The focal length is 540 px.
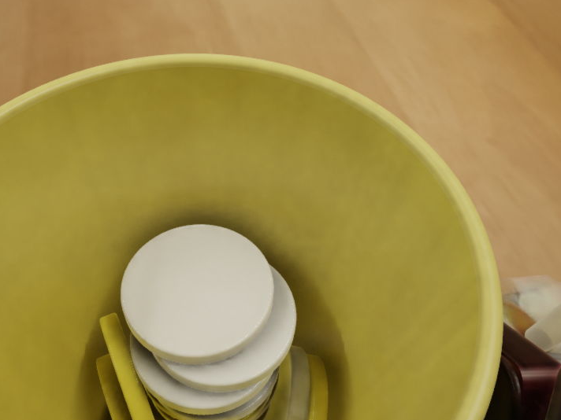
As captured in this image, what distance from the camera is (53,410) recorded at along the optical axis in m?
0.103

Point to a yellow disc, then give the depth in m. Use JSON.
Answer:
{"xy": [127, 369], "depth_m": 0.097}

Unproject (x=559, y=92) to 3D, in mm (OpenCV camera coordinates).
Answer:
(117, -50, 236)

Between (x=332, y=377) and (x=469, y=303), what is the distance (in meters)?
0.058

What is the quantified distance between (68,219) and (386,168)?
58 millimetres

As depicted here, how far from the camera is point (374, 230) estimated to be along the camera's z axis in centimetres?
9.3

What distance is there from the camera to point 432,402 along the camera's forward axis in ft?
0.217

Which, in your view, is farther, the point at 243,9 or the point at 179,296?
the point at 243,9

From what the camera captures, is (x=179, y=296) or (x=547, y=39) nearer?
(x=179, y=296)

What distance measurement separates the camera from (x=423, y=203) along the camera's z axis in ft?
0.263

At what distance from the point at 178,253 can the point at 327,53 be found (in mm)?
170

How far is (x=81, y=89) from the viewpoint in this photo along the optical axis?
8.6cm

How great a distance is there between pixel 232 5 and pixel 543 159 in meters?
0.159

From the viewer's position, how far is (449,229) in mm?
75

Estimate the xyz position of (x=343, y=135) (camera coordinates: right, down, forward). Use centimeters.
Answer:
(1.0, -1.2, 9.0)

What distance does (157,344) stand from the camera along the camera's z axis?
91 mm

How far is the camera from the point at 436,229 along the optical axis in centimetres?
7.8

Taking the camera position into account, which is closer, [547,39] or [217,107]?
[217,107]
